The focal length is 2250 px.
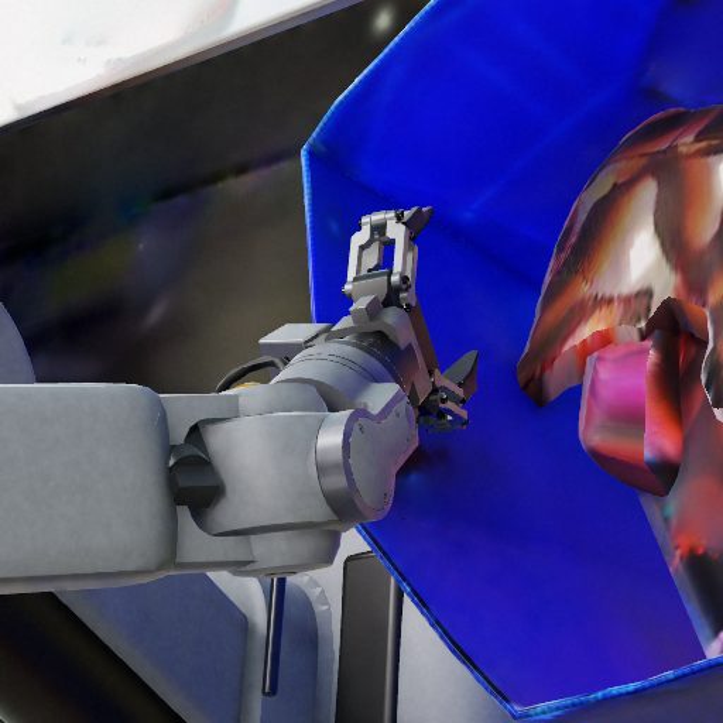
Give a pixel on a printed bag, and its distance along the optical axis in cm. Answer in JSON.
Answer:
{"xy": [637, 411], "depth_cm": 158.8}

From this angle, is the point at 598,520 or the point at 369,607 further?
the point at 369,607

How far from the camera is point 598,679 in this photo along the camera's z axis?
4.800 ft

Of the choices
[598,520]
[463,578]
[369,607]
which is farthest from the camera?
[369,607]

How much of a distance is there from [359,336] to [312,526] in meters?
0.175

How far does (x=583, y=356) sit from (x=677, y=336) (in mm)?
76

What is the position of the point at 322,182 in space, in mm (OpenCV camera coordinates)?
(-27, -126, 1589)

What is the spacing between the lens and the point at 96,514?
107.4 centimetres

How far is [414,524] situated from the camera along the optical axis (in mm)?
1484

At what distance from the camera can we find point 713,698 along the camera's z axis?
129.8cm

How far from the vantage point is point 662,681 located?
1266 millimetres

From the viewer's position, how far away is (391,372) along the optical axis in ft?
4.065

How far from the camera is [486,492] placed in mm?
1571

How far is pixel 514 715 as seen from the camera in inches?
51.37

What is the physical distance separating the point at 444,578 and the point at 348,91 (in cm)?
35.6

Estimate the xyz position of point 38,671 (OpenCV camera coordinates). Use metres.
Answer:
(-0.241, 0.232, 1.681)

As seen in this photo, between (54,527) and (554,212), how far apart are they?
0.777 meters

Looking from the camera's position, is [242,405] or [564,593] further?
[564,593]
